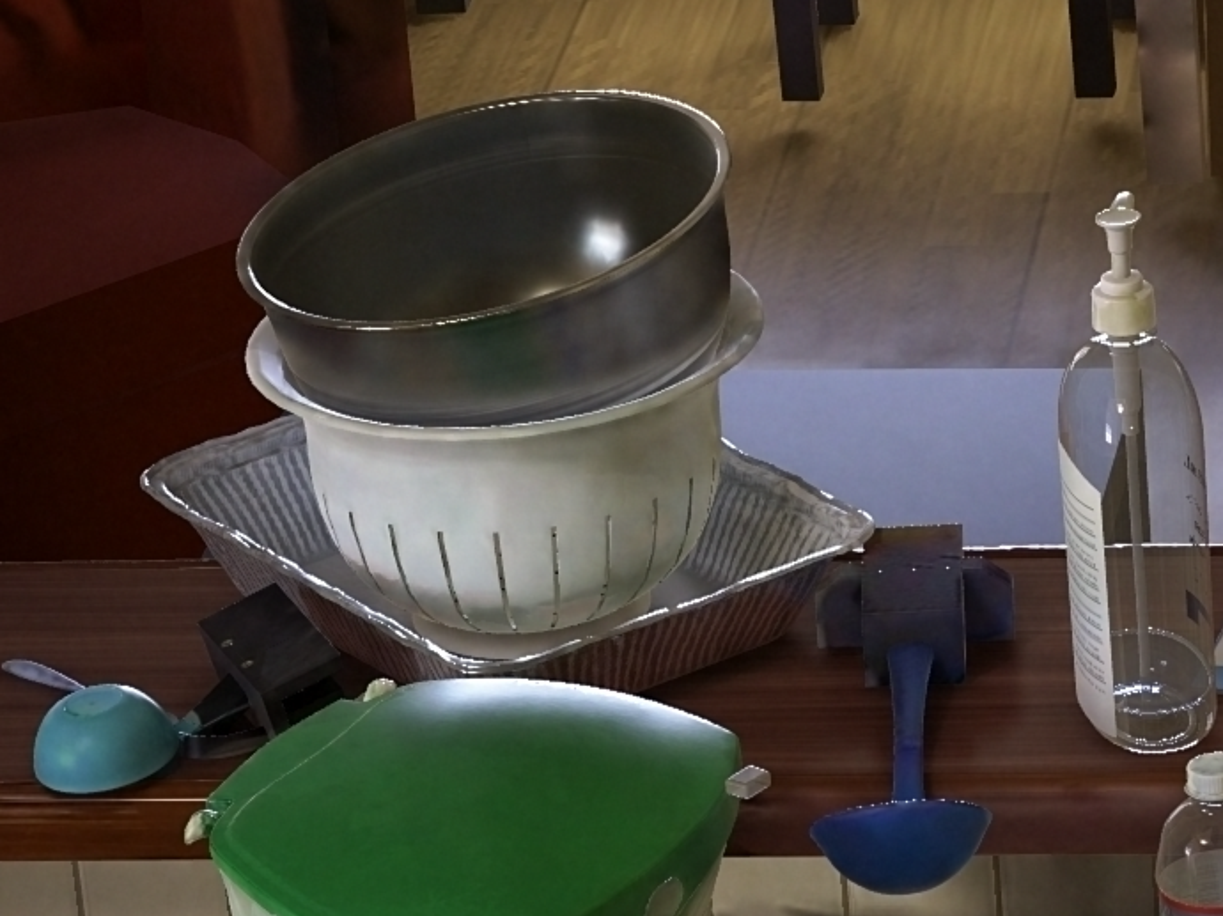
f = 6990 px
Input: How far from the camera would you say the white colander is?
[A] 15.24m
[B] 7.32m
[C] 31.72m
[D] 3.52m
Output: [D]
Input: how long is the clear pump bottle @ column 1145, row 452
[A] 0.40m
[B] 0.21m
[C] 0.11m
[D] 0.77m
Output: [B]
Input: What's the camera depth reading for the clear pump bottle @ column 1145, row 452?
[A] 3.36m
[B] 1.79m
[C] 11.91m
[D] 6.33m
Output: [A]
